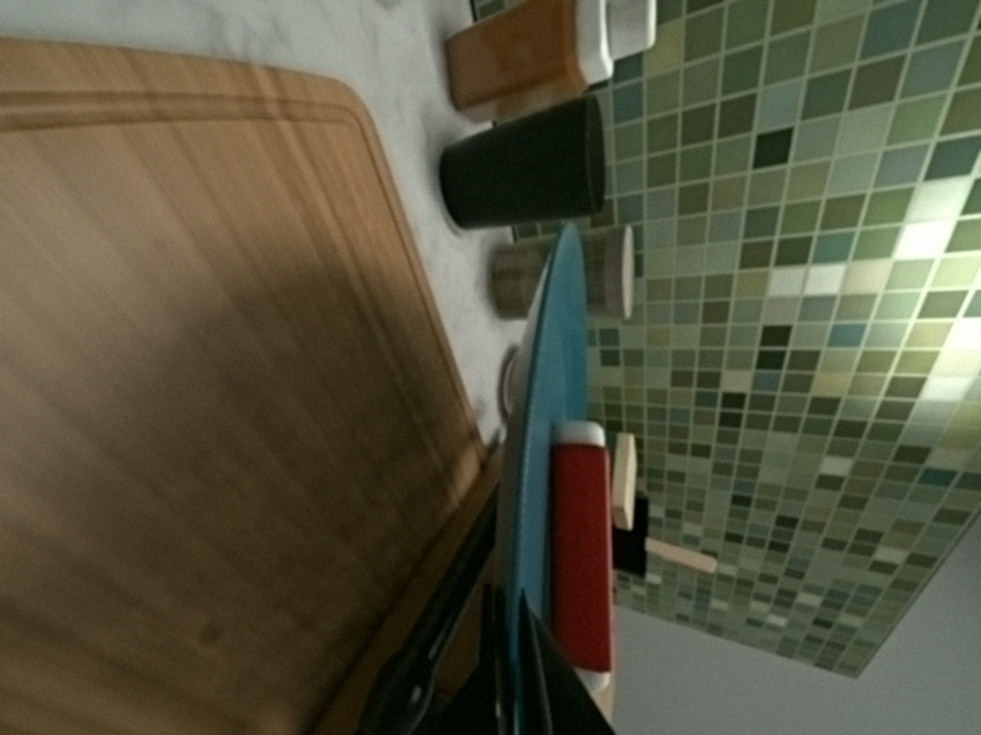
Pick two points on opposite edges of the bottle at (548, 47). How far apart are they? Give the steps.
Physical span ≈ 14.1 cm
Endpoints: (447, 79), (605, 30)
Apparent span = √((605 - 447)² + (79 - 30)²) = 165 px
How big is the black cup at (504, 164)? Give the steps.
Physical span ≈ 15.8 cm
Endpoints: (438, 172), (605, 153)
Apparent span = √((605 - 438)² + (172 - 153)²) = 168 px
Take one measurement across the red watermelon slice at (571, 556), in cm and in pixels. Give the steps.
Physical span ≈ 3.1 cm
Endpoints: (548, 556), (610, 556)
Apparent span = 610 - 548 = 62 px
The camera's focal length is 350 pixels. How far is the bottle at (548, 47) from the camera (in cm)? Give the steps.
Depth = focal length × physical span / apparent span = 350 × 14.1 / 165 = 29.9 cm
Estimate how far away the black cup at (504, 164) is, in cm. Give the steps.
Depth = focal length × physical span / apparent span = 350 × 15.8 / 168 = 32.9 cm
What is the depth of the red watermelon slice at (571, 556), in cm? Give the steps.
Depth = focal length × physical span / apparent span = 350 × 3.1 / 62 = 17.5 cm
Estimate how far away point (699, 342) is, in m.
0.470
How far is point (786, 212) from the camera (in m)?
0.363
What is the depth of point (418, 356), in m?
0.283
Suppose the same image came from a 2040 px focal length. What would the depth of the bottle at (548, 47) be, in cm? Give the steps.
Depth = focal length × physical span / apparent span = 2040 × 14.1 / 165 = 174.3 cm
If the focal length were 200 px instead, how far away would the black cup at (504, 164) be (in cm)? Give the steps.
Depth = focal length × physical span / apparent span = 200 × 15.8 / 168 = 18.8 cm
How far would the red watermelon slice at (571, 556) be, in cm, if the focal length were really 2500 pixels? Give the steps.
Depth = focal length × physical span / apparent span = 2500 × 3.1 / 62 = 125.0 cm
